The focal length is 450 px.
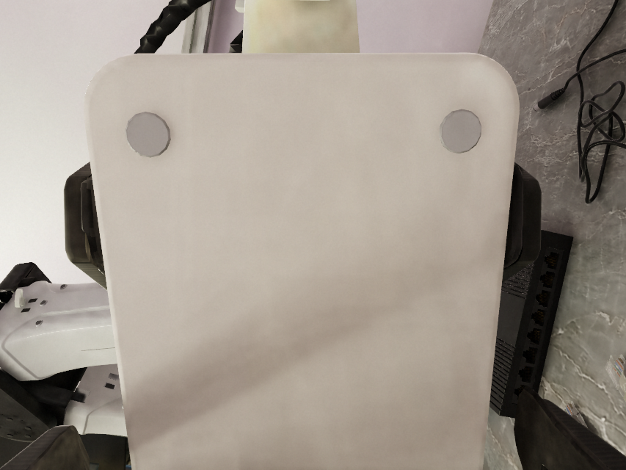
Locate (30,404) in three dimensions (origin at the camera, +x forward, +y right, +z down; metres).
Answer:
(0.350, -0.218, 0.130)

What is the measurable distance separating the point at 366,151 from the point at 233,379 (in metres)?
0.047

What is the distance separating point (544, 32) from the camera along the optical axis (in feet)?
1.441

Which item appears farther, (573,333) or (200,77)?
(573,333)

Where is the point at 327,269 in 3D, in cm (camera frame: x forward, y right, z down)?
(7.8, 0.3, 0.6)

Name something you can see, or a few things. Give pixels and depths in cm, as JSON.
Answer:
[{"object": "white box", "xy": [240, 343], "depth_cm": 8.0}]

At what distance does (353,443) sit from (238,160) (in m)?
0.057

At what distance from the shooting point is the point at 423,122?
72 mm

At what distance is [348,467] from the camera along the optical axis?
3.47 inches

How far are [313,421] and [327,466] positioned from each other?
0.011 meters

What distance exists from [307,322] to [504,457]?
35.8cm

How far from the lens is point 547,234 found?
1.079ft

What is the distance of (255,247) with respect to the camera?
0.076 m

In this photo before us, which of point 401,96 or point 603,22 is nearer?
point 401,96

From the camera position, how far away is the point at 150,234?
75 millimetres

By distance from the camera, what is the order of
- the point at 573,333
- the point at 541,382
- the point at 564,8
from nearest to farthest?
the point at 573,333 < the point at 541,382 < the point at 564,8

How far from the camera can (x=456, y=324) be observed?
81mm

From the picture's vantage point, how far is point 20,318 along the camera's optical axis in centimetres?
32.3
